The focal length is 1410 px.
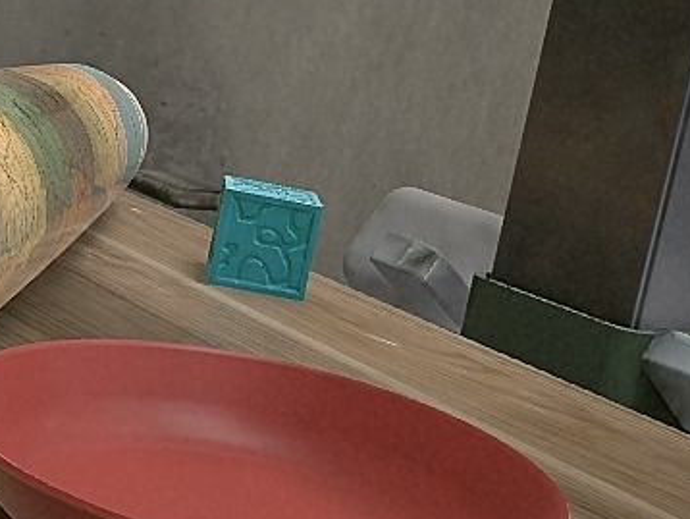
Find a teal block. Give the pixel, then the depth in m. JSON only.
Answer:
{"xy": [282, 218], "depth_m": 0.718}

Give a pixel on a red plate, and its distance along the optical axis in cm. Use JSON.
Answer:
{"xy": [330, 491], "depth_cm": 44.4}

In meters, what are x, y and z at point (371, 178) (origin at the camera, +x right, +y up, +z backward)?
(0.034, 0.107, -1.864)

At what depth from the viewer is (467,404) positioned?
0.60 m

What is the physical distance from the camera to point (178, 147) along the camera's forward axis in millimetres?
1654

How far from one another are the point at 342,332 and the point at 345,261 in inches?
20.60

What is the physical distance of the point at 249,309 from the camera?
2.245ft

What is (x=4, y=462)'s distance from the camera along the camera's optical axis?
1.081 ft

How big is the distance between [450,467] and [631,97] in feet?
1.71

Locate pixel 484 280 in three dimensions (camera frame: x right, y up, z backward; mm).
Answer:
(96, -14, -987)

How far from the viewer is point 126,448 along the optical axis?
1.431 ft

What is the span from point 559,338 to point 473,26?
1.04m

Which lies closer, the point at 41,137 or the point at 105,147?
the point at 41,137

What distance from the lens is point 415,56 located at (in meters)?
1.86

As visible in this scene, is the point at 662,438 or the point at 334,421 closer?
the point at 334,421

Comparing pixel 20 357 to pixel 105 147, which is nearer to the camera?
pixel 20 357

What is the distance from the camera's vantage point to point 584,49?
3.089ft

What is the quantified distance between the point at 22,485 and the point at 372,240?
0.87 meters

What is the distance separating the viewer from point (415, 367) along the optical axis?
0.64 metres
